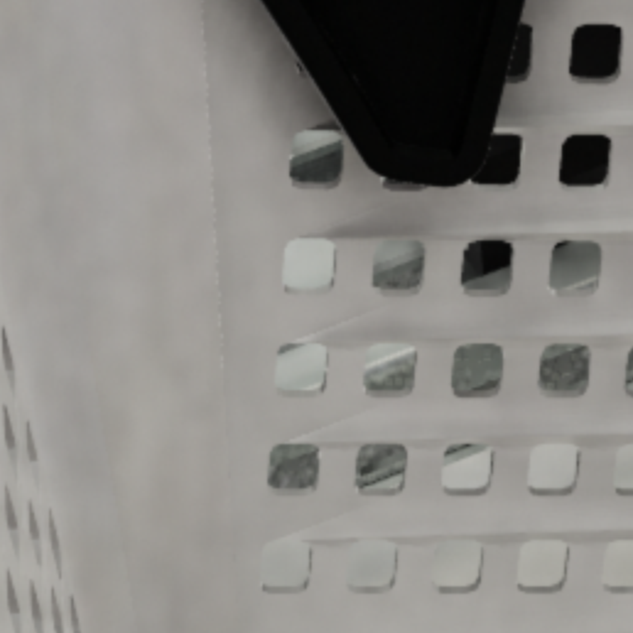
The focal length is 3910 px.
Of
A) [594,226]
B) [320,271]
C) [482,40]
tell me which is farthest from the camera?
[320,271]

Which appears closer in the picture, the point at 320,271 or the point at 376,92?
the point at 376,92

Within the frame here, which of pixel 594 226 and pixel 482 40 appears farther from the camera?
pixel 594 226

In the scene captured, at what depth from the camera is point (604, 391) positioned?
460 millimetres

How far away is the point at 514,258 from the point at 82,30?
61mm

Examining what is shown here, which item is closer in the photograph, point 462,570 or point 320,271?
point 462,570

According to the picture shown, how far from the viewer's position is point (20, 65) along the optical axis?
414mm

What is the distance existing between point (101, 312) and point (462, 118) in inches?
1.89

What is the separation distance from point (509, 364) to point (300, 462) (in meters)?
0.13

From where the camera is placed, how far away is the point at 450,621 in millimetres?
475

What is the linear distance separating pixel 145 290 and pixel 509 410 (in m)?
0.05

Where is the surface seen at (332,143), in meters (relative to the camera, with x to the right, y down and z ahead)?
(0.002, -0.027, 0.609)

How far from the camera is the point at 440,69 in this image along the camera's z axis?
0.42 m

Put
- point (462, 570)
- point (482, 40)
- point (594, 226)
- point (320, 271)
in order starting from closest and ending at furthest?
point (482, 40), point (594, 226), point (462, 570), point (320, 271)

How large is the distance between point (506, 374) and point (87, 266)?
0.05 m

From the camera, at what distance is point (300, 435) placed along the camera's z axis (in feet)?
1.50

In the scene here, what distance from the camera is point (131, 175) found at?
43.2 centimetres

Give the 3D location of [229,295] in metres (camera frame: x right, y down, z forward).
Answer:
(-0.010, -0.002, 0.445)

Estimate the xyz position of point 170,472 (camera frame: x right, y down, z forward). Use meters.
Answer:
(-0.017, 0.018, 0.456)

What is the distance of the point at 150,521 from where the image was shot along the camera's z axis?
45.7cm

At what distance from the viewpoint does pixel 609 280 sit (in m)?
0.45

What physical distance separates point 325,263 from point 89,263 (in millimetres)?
157

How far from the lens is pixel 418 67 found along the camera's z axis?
42.1 cm
